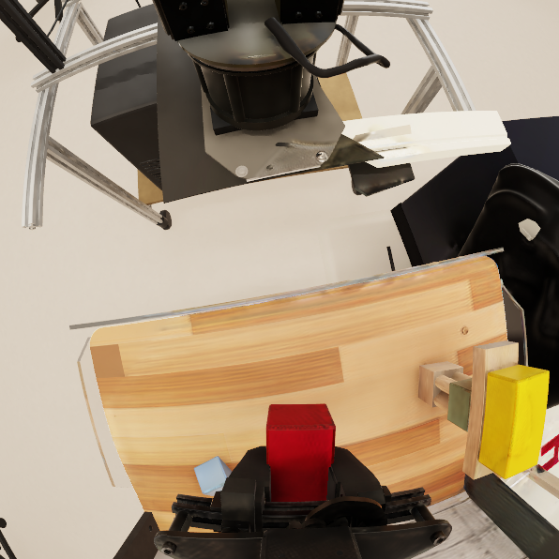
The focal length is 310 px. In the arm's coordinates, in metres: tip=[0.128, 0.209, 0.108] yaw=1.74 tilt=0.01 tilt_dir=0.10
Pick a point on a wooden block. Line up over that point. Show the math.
Wooden block: pixel (434, 369)
Going straight down, the gripper lands at: (291, 398)
Error right in the picture ≈ 0.116 m
Error up in the picture ≈ 0.025 m
Picture right, in the arm's axes = (cos(yaw), sin(yaw)) = (cos(1.74), sin(1.74)) = (-0.168, 0.986)
Picture up, in the arm's axes = (-sin(yaw), cos(yaw)) = (-0.986, -0.168)
Move = error right × picture right + error up × picture up = 0.116 × (-0.168, 0.986) + 0.025 × (-0.986, -0.168) = (-0.044, 0.110) m
Target = tip + move = (0.128, 0.209) + (-0.044, 0.110) = (0.084, 0.319) m
Length of the move = √((-0.044)² + 0.110²) = 0.118 m
Already lined up (within 0.02 m)? 0.118 ≥ 0.02, so no
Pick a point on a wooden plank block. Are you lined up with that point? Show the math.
Wooden plank block: pixel (489, 359)
Going straight down, the gripper lands at: (291, 398)
Error right in the picture ≈ 0.113 m
Error up in the picture ≈ 0.047 m
Picture right, in the arm's axes = (cos(yaw), sin(yaw)) = (cos(1.74), sin(1.74)) = (-0.168, 0.986)
Picture up, in the arm's axes = (-sin(yaw), cos(yaw)) = (-0.986, -0.168)
Move = error right × picture right + error up × picture up = 0.113 × (-0.168, 0.986) + 0.047 × (-0.986, -0.168) = (-0.065, 0.104) m
Target = tip + move = (0.128, 0.209) + (-0.065, 0.104) = (0.063, 0.313) m
Length of the move = √((-0.065)² + 0.104²) = 0.123 m
Lined up (within 0.02 m)? 0.123 ≥ 0.02, so no
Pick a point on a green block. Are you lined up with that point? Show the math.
Green block: pixel (460, 415)
Going straight down, the gripper lands at: (291, 398)
Error right in the picture ≈ 0.111 m
Error up in the picture ≈ 0.002 m
Picture right, in the arm's axes = (cos(yaw), sin(yaw)) = (cos(1.74), sin(1.74)) = (-0.168, 0.986)
Picture up, in the arm's axes = (-sin(yaw), cos(yaw)) = (-0.986, -0.168)
Move = error right × picture right + error up × picture up = 0.111 × (-0.168, 0.986) + 0.002 × (-0.986, -0.168) = (-0.021, 0.109) m
Target = tip + move = (0.128, 0.209) + (-0.021, 0.109) = (0.107, 0.318) m
Length of the move = √((-0.021)² + 0.109²) = 0.111 m
Lined up (within 0.02 m)? 0.111 ≥ 0.02, so no
